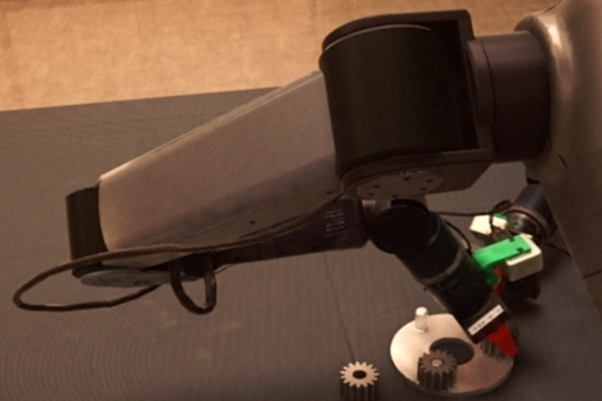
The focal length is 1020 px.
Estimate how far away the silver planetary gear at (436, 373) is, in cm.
112.2
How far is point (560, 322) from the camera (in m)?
1.20
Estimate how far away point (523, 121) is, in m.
0.68
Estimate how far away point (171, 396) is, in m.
1.12
